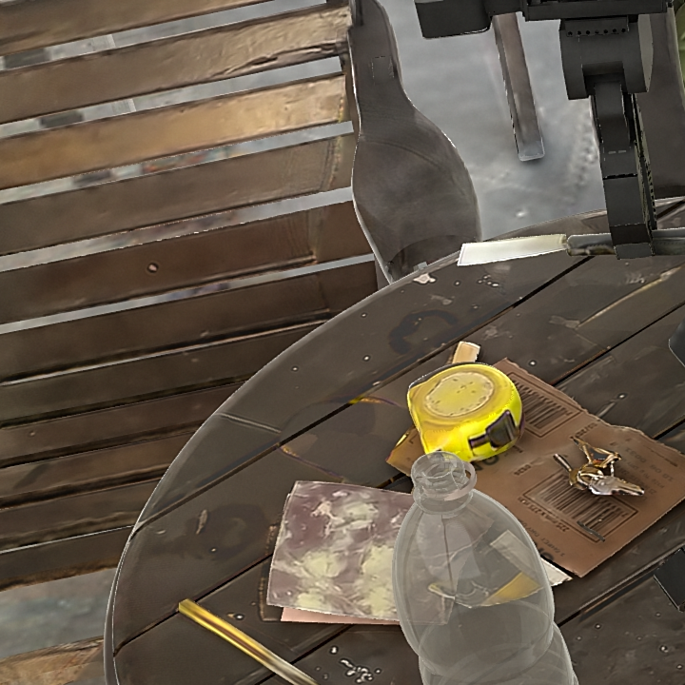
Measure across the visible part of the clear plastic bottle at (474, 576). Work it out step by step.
Physical span ~ 8.8 cm
Endpoints: (394, 599), (541, 558)
Span in pixels = sqrt((541 - 394)**2 + (599 - 558)**2) = 153 px
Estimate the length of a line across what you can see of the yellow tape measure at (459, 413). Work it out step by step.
Physical span ~ 7.5 cm
Endpoints: (417, 429), (518, 393)
Span in pixels = sqrt((518 - 417)**2 + (429 - 393)**2) = 107 px
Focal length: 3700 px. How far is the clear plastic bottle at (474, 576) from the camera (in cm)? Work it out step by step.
Depth = focal length * physical span / span in pixels = 3700 * 8.8 / 153 = 212.8 cm
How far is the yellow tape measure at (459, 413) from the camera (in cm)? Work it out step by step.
Depth = focal length * physical span / span in pixels = 3700 * 7.5 / 107 = 259.3 cm
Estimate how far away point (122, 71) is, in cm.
334.4
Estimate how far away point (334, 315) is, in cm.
330.6
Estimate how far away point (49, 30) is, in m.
3.34
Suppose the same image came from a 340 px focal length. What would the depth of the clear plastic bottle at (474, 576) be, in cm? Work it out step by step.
Depth = focal length * physical span / span in pixels = 340 * 8.8 / 153 = 19.6 cm
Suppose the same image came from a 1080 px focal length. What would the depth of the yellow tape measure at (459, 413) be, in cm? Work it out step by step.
Depth = focal length * physical span / span in pixels = 1080 * 7.5 / 107 = 75.7 cm
